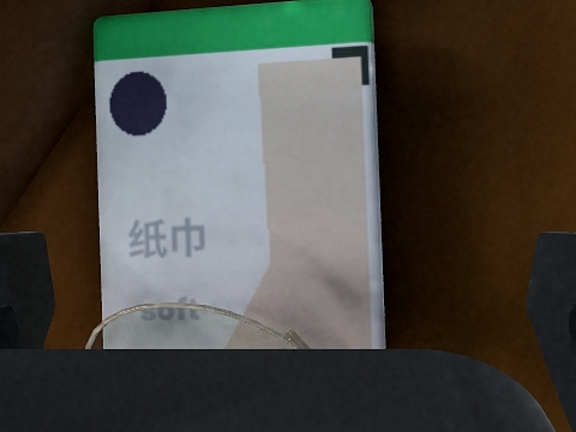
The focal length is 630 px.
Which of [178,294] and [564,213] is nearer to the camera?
[178,294]

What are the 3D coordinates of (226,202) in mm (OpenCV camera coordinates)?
(-14, -3, 144)

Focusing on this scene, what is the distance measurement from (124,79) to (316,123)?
0.046 m

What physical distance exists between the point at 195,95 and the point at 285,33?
0.025 metres

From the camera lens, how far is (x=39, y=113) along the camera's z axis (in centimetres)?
15.3

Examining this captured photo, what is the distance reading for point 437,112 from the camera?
0.172 meters

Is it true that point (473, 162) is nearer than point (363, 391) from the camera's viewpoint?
No

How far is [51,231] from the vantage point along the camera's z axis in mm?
171

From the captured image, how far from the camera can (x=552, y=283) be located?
9.6 centimetres

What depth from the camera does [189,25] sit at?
145 mm

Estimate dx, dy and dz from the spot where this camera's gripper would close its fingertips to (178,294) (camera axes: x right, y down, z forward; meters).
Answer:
(-0.026, 0.009, 0.040)

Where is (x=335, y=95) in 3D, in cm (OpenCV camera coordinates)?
(1.1, -2.7, 14.1)

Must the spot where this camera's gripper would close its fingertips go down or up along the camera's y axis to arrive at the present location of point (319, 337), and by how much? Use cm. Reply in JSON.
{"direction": "down", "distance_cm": 1.8}

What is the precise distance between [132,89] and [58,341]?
0.238 ft

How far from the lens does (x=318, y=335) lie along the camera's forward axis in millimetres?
141

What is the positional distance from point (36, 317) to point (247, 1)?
11.0cm

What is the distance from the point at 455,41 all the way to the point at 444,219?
0.048 m

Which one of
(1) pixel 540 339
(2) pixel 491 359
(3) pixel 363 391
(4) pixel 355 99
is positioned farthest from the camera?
(2) pixel 491 359

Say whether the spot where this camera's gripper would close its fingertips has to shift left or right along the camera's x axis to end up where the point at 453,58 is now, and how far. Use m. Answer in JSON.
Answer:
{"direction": "right", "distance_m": 0.044}

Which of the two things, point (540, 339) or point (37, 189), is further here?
point (37, 189)

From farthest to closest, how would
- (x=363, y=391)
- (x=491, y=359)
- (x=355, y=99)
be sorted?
(x=491, y=359)
(x=355, y=99)
(x=363, y=391)

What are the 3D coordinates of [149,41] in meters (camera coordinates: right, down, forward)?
(-0.032, -0.040, 0.146)

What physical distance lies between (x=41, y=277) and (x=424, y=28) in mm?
122

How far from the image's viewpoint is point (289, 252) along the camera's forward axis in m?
0.142

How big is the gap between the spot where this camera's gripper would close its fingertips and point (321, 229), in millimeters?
38

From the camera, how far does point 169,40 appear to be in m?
0.145

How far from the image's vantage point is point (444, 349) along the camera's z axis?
16.9 centimetres
